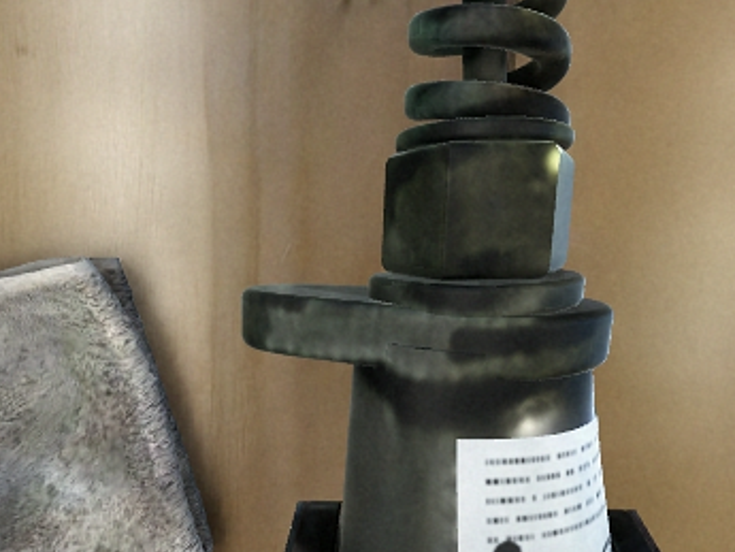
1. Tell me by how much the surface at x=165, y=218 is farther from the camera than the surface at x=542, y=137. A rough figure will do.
roughly 9 inches
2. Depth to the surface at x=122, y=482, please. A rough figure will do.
roughly 11 inches
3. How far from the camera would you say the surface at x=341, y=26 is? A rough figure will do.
roughly 11 inches
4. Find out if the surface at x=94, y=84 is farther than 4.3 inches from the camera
yes
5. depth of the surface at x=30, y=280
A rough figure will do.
roughly 10 inches
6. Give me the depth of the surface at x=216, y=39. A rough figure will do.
roughly 11 inches
